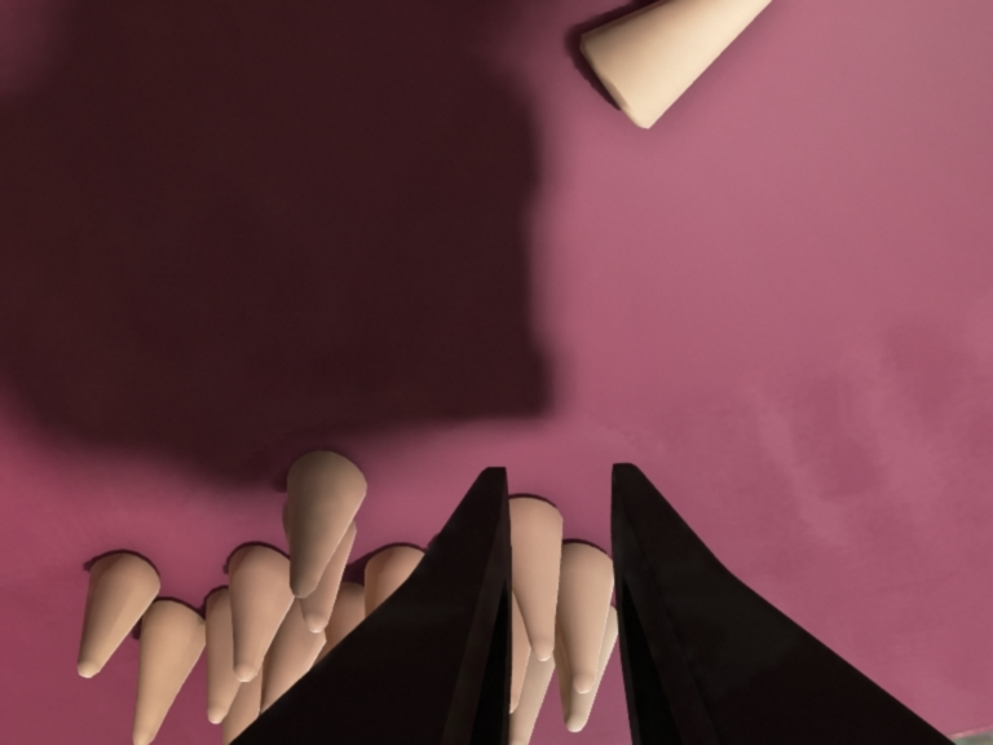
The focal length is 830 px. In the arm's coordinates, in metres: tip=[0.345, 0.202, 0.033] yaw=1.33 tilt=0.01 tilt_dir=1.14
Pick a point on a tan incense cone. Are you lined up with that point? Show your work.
Tan incense cone: pixel (254, 568)
Spot straight below the gripper: (545, 271)
Error right in the picture: about -0.078 m
Error up in the picture: about -0.077 m
Picture right, in the arm's axes = (cos(yaw), sin(yaw)) = (cos(1.33), sin(1.33)) = (0.238, 0.971)
Picture up, in the arm's axes = (-sin(yaw), cos(yaw)) = (-0.971, 0.238)
Move = error right * picture right + error up * picture up = -0.078 * (0.238, 0.971) + (-0.077) * (-0.971, 0.238) = (0.056, -0.094) m
Goal = tip + move = (0.345, 0.202) + (0.056, -0.094) = (0.401, 0.108) m
Distance to move = sqrt(0.056^2 + (-0.094)^2) = 0.109 m
Lined up (within 0.02 m)? 0.109 >= 0.02, so no
